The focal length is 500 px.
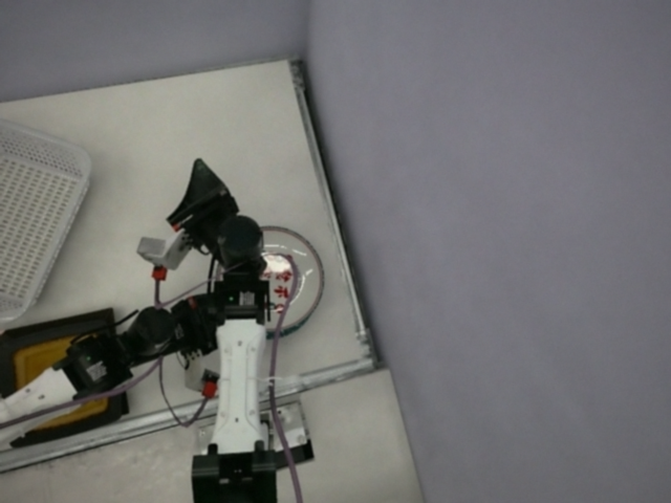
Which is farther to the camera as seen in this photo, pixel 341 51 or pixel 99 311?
pixel 99 311

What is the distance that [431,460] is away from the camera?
0.878m

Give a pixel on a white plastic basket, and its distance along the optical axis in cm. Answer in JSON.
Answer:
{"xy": [25, 306], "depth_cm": 89.0}

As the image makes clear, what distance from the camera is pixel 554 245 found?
1.280 feet

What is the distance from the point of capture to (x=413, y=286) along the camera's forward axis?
76.3cm

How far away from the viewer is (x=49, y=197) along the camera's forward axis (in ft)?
3.397

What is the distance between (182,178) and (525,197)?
0.834 m

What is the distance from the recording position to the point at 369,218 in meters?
0.936

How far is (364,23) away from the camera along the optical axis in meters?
0.722

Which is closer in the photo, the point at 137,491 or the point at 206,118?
the point at 137,491

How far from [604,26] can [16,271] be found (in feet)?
3.518

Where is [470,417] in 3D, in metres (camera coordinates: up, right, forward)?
(-0.214, 0.174, 0.648)

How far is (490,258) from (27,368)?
2.915 feet

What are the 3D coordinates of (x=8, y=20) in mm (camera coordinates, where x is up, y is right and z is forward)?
(399, -563, 867)

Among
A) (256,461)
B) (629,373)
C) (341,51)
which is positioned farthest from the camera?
(341,51)

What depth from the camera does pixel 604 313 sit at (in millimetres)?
350

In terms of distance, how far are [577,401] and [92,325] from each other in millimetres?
872

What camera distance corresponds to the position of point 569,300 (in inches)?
15.18
